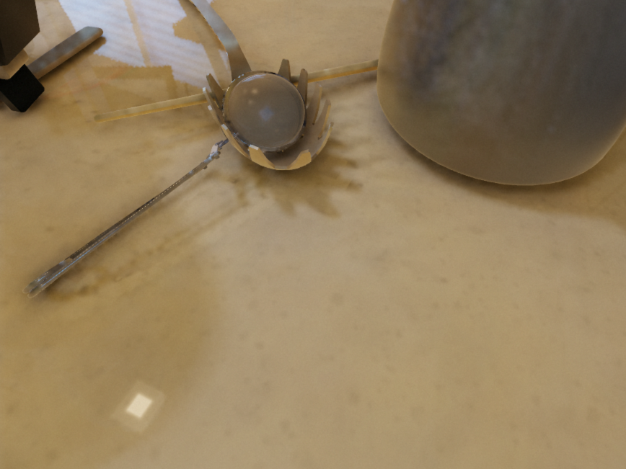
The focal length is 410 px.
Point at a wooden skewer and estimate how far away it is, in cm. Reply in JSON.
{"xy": [174, 104], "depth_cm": 22.9}
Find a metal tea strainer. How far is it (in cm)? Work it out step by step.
Position in the image: (278, 123)
Endpoints: (222, 111), (306, 111)
Span in the image = 306 − 222 = 84 px
Actual span ≈ 4.4 cm
Depth = focal length × actual span / span in the image = 410 × 4.4 / 84 = 21.5 cm
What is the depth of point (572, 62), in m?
0.177
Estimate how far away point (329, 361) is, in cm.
16.2
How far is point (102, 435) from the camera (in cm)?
13.9
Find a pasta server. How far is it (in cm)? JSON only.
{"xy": [313, 135], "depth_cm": 23.2}
